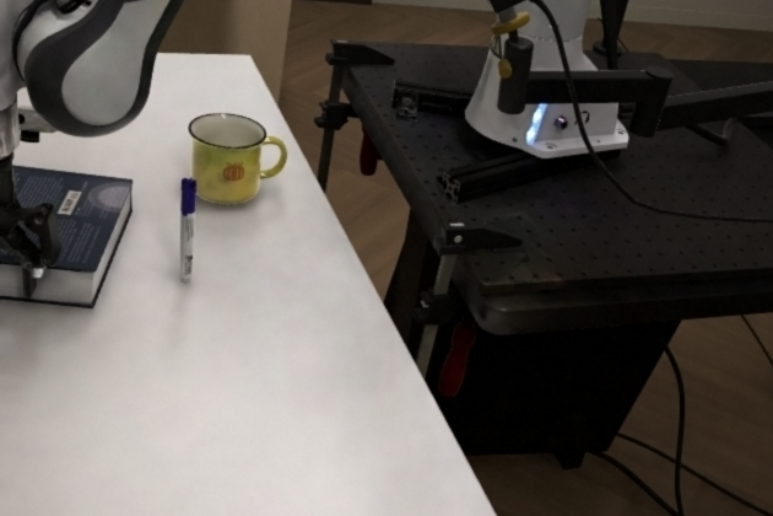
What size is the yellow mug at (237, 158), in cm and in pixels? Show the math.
Real span ≈ 12.3 cm
Edges: (191, 158), (286, 158)
Span in the image = 286 - 191 = 95 px
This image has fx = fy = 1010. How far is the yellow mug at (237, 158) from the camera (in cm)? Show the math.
Depth = focal length × real span / span in the image = 1010 × 12.3 / 95 = 130.8 cm
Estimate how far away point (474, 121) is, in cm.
131.5
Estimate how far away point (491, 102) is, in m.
1.291
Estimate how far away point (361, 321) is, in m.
1.156
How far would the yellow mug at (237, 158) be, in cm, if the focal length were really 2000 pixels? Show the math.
Depth = focal length × real span / span in the image = 2000 × 12.3 / 95 = 258.9 cm
